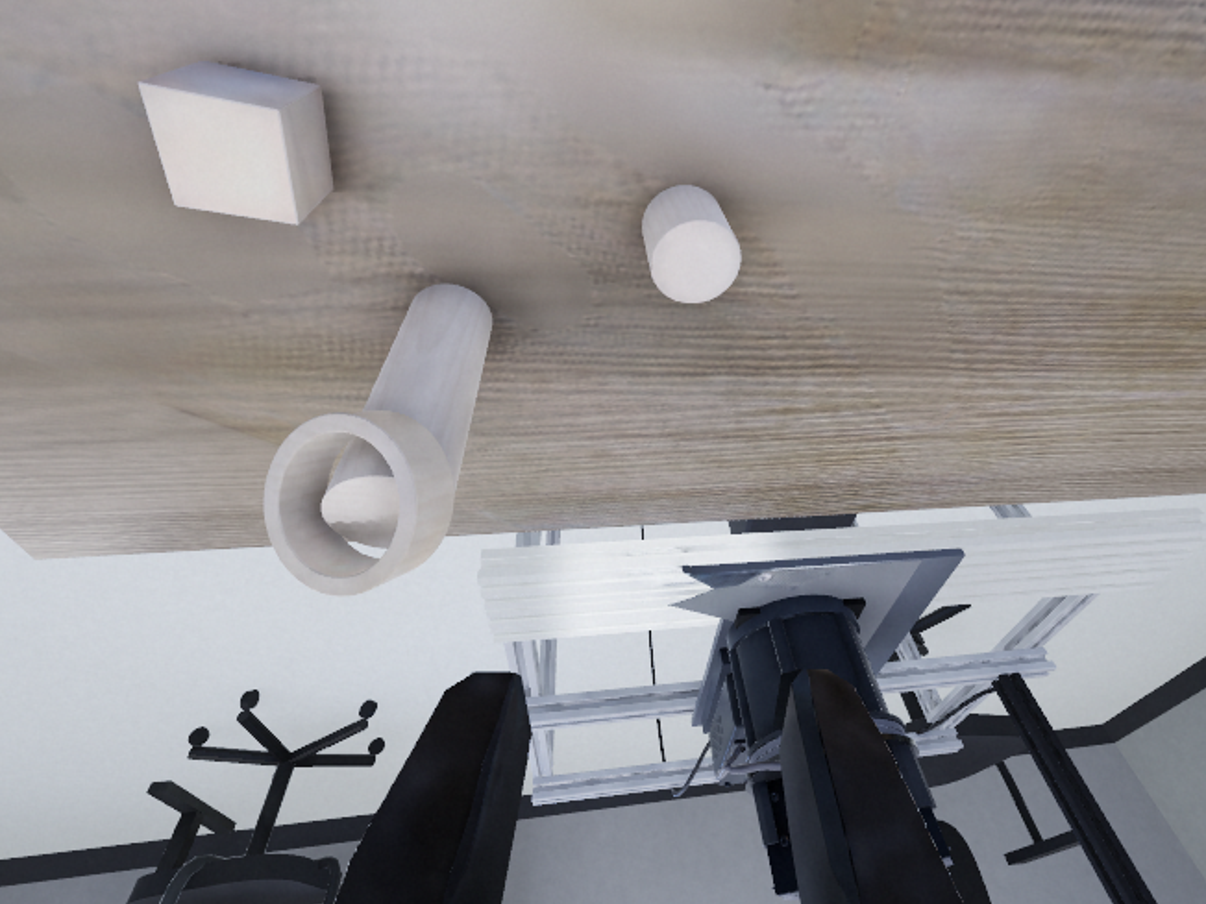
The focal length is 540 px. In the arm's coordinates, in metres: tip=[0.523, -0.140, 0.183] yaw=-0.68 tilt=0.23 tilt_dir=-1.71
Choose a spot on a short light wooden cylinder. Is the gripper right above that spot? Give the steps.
Short light wooden cylinder: pixel (705, 250)
Where the gripper would land: (617, 323)
Gap right in the picture ≈ 0.028 m
Gap up in the picture ≈ 0.045 m
Picture right, in the arm's axes = (cos(yaw), sin(yaw)) = (cos(-0.68), sin(-0.68)) = (0.778, -0.629)
Picture up, in the arm's axes = (-sin(yaw), cos(yaw)) = (0.629, 0.778)
Move = gap right · picture right + gap up · picture up = 0.028 · (0.778, -0.629) + 0.045 · (0.629, 0.778) = (0.050, 0.017) m
New position = tip + move = (0.523, -0.140) + (0.050, 0.017) = (0.573, -0.123) m
Distance to move = √(0.050² + 0.017²) = 0.053 m
Lined up (within 0.02 m)? 0.053 ≥ 0.02, so no
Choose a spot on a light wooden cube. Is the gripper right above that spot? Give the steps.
Light wooden cube: pixel (219, 143)
Where the gripper would land: (617, 323)
Gap right in the picture ≈ -0.095 m
Gap up in the picture ≈ 0.080 m
Picture right, in the arm's axes = (cos(yaw), sin(yaw)) = (cos(-0.68), sin(-0.68)) = (0.778, -0.629)
Picture up, in the arm's axes = (-sin(yaw), cos(yaw)) = (0.629, 0.778)
Move = gap right · picture right + gap up · picture up = -0.095 · (0.778, -0.629) + 0.080 · (0.629, 0.778) = (-0.024, 0.122) m
New position = tip + move = (0.523, -0.140) + (-0.024, 0.122) = (0.499, -0.018) m
Distance to move = √((-0.024)² + 0.122²) = 0.124 m
Lined up (within 0.02 m)? 0.124 ≥ 0.02, so no
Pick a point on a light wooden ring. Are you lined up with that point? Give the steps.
Light wooden ring: pixel (411, 457)
Where the gripper would land: (617, 323)
Gap right in the picture ≈ -0.050 m
Gap up in the picture ≈ 0.029 m, after correcting for the viewing angle (in raw pixels, the point is below the landing spot)
Picture right, in the arm's axes = (cos(yaw), sin(yaw)) = (cos(-0.68), sin(-0.68)) = (0.778, -0.629)
Picture up, in the arm's axes = (-sin(yaw), cos(yaw)) = (0.629, 0.778)
Move = gap right · picture right + gap up · picture up = -0.050 · (0.778, -0.629) + 0.029 · (0.629, 0.778) = (-0.021, 0.054) m
New position = tip + move = (0.523, -0.140) + (-0.021, 0.054) = (0.502, -0.086) m
Distance to move = √((-0.021)² + 0.054²) = 0.058 m
Lined up (within 0.02 m)? 0.058 ≥ 0.02, so no
